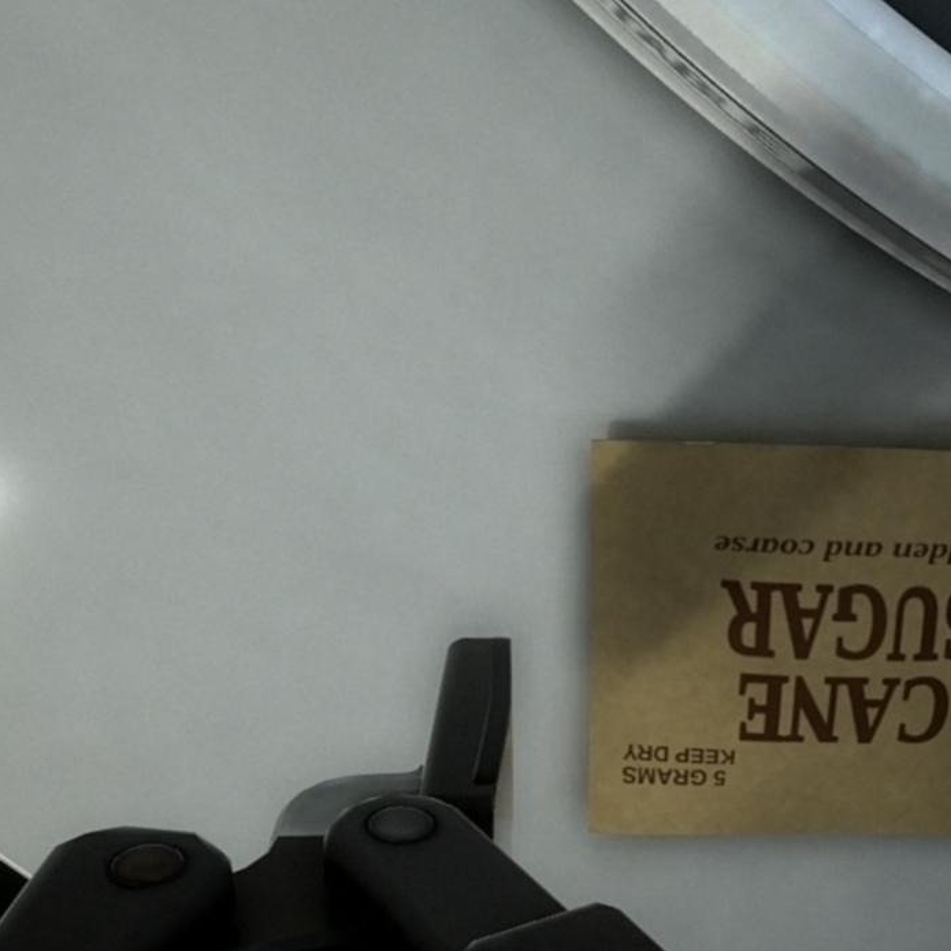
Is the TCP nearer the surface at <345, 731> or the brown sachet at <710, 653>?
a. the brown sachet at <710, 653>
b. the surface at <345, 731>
a

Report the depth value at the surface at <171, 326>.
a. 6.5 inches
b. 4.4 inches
a

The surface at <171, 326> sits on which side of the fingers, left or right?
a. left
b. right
a

